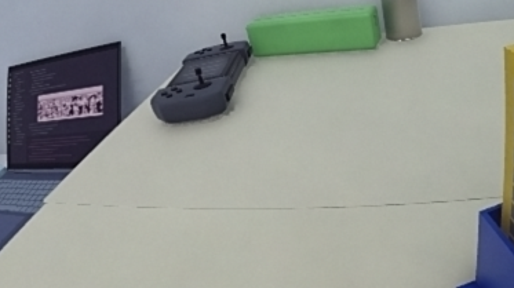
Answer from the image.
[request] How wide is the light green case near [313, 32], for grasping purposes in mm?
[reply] roughly 60 mm
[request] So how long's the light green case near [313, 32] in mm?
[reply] roughly 195 mm
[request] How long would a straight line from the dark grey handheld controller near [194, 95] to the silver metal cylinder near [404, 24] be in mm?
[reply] roughly 295 mm
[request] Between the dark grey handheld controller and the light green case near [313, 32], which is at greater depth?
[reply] the light green case
